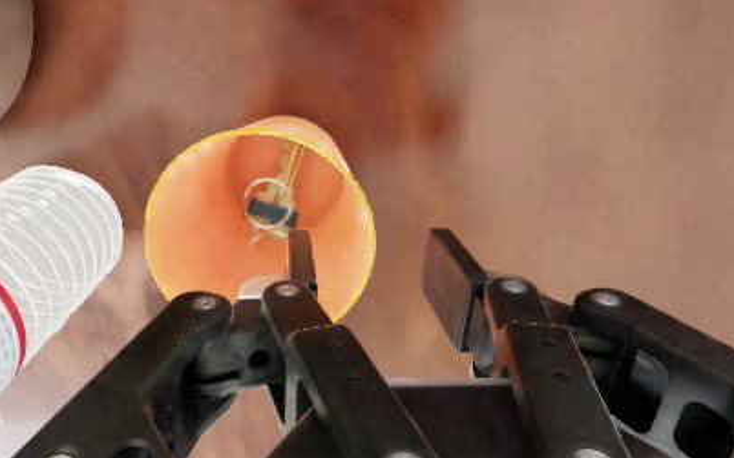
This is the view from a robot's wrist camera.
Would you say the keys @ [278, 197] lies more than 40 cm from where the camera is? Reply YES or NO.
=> NO
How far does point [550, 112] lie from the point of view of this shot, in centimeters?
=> Roughly 25 cm from the viewpoint.
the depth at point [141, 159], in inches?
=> Looks like 10 in.
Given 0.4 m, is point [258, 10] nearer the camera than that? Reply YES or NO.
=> YES
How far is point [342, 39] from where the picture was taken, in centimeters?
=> Its depth is about 23 cm.
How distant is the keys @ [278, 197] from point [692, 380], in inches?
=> It's about 7 in.
